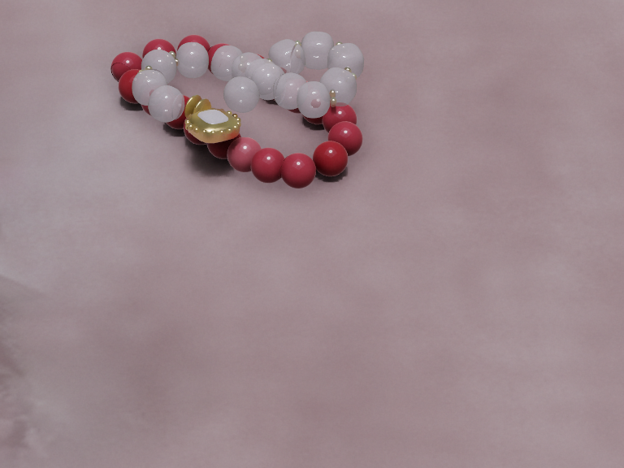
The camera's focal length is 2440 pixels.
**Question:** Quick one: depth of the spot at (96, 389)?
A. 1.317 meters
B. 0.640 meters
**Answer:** B

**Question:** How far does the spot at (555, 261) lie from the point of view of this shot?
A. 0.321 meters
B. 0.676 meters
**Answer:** B

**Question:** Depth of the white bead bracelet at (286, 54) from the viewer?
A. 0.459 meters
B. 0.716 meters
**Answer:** B

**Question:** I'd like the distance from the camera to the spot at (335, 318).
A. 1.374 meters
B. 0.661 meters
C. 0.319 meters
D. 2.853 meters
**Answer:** B

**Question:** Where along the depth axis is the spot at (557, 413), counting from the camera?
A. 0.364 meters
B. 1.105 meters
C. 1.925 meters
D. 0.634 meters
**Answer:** D

